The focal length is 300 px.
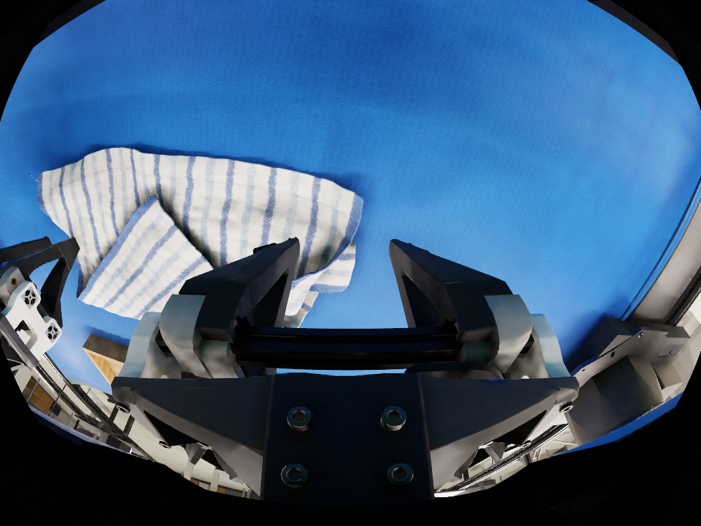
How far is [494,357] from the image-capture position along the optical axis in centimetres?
8.1

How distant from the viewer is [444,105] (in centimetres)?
14.3

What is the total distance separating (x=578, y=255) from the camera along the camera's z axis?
0.647 ft

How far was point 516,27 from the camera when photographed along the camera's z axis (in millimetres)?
110

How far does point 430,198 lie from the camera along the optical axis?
0.582ft

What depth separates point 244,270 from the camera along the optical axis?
0.346 ft

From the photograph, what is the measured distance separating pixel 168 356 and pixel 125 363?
0.017m

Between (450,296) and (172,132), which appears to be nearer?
(450,296)

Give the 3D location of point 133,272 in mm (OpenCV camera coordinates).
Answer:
(-176, 8, 197)

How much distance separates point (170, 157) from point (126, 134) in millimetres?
44

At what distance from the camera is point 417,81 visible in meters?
0.135

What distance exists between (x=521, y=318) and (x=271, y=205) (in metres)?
0.148

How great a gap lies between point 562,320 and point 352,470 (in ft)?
0.967

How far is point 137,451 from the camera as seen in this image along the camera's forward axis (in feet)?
2.050

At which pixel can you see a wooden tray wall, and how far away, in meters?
(111, 354), 0.275 meters

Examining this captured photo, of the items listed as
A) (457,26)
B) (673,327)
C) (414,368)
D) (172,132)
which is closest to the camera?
(414,368)

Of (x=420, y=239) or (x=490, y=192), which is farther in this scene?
(x=420, y=239)

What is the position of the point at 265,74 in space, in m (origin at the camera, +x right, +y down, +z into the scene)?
(-0.046, -0.102, 0.134)
